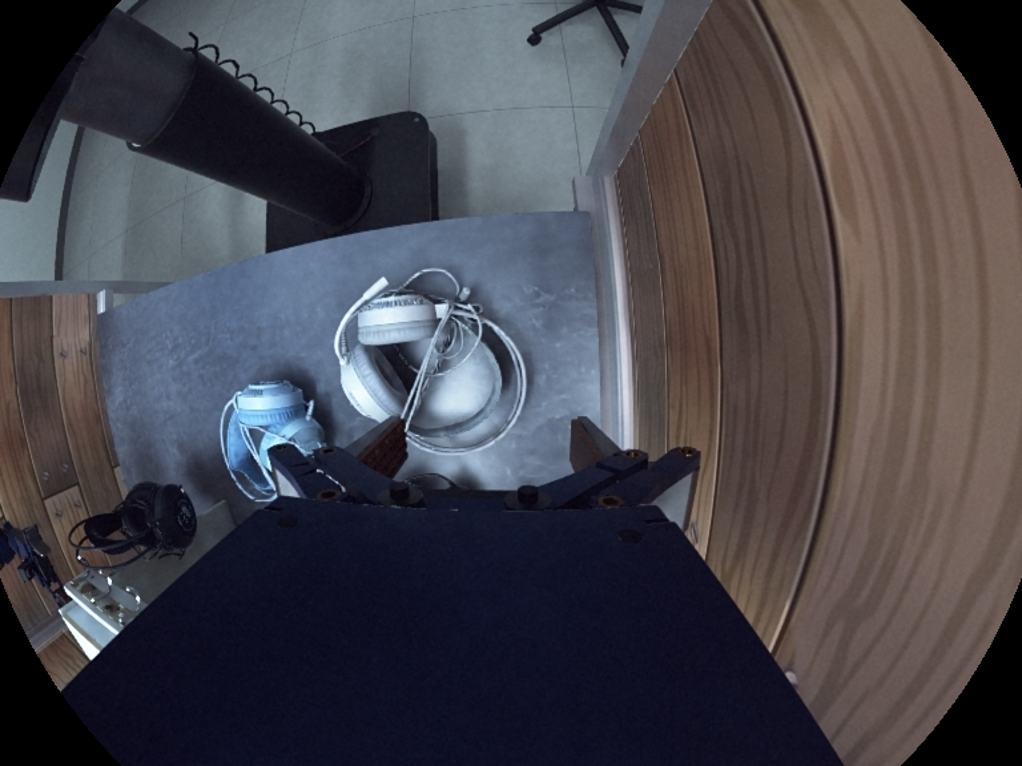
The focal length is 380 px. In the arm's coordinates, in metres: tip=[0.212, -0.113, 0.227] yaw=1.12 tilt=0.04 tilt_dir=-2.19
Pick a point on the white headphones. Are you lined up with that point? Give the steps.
White headphones: pixel (378, 384)
Spot straight below the gripper: (511, 360)
Gap right in the image ~ -0.145 m
Gap up in the image ~ -0.016 m
Image right, in the arm's axes = (cos(yaw), sin(yaw)) = (cos(1.12), sin(1.12)) = (0.436, 0.900)
Image up, in the arm's axes = (-sin(yaw), cos(yaw)) = (-0.900, 0.436)
Move = gap right * image right + gap up * image up = -0.145 * (0.436, 0.900) + (-0.016) * (-0.900, 0.436) = (-0.049, -0.137) m
Goal = tip + move = (0.212, -0.113) + (-0.049, -0.137) = (0.163, -0.250) m
Distance to move = sqrt((-0.049)**2 + (-0.137)**2) = 0.145 m
Lined up (within 0.02 m)? 0.145 >= 0.02, so no
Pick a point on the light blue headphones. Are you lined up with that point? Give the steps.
Light blue headphones: pixel (310, 436)
Spot straight below the gripper: (511, 360)
Gap right in the image ~ -0.270 m
Gap up in the image ~ -0.095 m
Image right, in the arm's axes = (cos(yaw), sin(yaw)) = (cos(1.12), sin(1.12)) = (0.436, 0.900)
Image up, in the arm's axes = (-sin(yaw), cos(yaw)) = (-0.900, 0.436)
Move = gap right * image right + gap up * image up = -0.270 * (0.436, 0.900) + (-0.095) * (-0.900, 0.436) = (-0.032, -0.284) m
Goal = tip + move = (0.212, -0.113) + (-0.032, -0.284) = (0.180, -0.397) m
Distance to move = sqrt((-0.032)**2 + (-0.284)**2) = 0.286 m
Lined up (within 0.02 m)? 0.286 >= 0.02, so no
